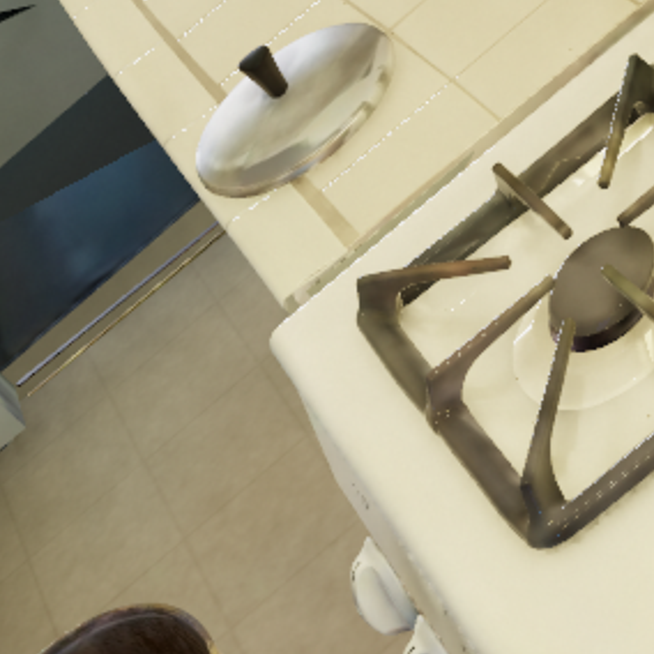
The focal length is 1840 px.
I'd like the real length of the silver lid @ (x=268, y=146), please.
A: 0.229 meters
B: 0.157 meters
B: 0.157 meters
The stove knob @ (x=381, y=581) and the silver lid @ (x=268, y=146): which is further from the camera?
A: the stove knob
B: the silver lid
B: the silver lid
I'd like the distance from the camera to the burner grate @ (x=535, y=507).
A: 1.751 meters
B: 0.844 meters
B: 0.844 meters
